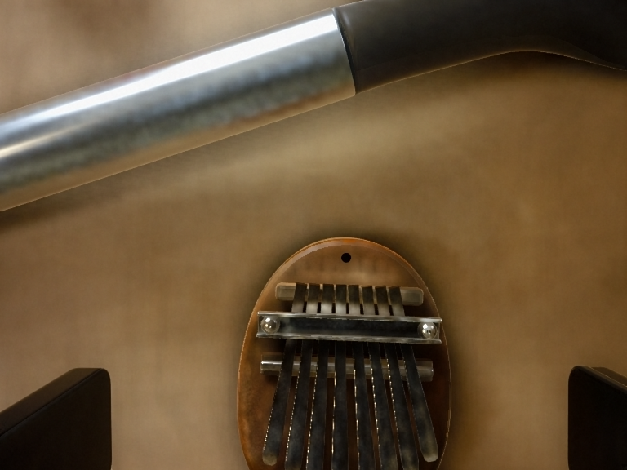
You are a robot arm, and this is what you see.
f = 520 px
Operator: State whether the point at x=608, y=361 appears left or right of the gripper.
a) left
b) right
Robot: b
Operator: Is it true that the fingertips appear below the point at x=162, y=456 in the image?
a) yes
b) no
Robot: b
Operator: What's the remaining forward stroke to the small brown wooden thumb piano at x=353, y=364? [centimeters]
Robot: 0.9 centimeters
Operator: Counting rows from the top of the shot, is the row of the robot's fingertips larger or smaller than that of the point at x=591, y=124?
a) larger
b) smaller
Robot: a
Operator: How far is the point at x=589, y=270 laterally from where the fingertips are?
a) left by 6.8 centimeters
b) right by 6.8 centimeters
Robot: b
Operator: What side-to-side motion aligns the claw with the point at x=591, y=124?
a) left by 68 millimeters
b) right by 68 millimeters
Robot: b
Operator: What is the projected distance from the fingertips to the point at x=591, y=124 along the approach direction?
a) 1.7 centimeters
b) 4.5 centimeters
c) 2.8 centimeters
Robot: c
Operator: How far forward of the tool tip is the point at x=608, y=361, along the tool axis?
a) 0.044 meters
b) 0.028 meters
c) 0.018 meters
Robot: b
